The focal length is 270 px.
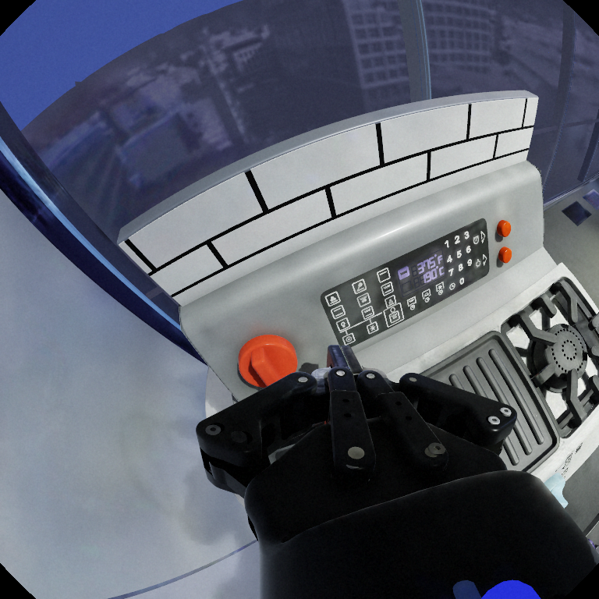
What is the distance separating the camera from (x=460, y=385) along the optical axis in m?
0.177

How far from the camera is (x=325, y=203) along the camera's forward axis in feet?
0.546

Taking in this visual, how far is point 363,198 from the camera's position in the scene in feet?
0.565

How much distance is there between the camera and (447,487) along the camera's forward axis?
1.35 inches

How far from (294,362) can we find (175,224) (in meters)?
0.124

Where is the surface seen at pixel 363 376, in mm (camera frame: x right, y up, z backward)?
(30, -36, -123)

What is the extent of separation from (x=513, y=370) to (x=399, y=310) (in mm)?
112

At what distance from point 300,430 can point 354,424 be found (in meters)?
0.044

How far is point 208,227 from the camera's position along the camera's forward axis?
0.493 feet

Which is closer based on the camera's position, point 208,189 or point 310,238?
point 208,189

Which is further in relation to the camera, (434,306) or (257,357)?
(434,306)

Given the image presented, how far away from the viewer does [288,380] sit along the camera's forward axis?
0.117 meters

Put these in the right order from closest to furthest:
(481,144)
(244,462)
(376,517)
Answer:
(376,517) → (244,462) → (481,144)

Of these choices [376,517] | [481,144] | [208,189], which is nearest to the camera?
[376,517]

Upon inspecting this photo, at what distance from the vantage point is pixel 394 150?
0.487ft

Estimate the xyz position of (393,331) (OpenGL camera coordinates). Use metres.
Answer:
(0.078, -0.027, -0.217)

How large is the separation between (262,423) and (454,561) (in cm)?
8.0

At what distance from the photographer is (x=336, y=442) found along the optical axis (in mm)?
74

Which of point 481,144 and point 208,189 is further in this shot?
point 481,144

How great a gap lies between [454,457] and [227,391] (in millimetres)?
629

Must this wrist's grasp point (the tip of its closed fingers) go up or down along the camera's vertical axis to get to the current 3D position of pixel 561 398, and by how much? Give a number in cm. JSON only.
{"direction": "down", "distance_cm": 5.6}

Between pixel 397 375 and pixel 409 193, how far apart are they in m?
0.140

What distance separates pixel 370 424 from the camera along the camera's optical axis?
9.1cm

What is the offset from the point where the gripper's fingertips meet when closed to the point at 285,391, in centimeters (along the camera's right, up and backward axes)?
(-3.1, 0.0, 6.1)

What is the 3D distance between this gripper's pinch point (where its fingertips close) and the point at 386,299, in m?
0.064

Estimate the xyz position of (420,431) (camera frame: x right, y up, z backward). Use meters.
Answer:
(0.040, -0.043, -0.077)

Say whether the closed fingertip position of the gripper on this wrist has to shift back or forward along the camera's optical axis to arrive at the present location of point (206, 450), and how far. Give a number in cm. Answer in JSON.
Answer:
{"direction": "back", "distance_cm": 9.2}
